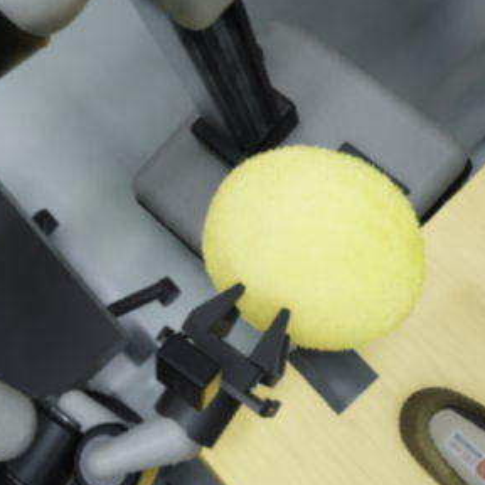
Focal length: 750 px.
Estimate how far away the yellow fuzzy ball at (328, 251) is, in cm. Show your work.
True size ≈ 17.9 cm
Edge pixels: (207, 212), (422, 283)
Apparent size = √((422 - 207)² + (283 - 212)²) = 226 px
Distance from the camera = focal length · true size / apparent size = 750 · 17.9 / 226 = 59.4 cm
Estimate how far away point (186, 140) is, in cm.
146.6
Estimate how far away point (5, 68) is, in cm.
37.0
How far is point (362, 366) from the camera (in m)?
0.739
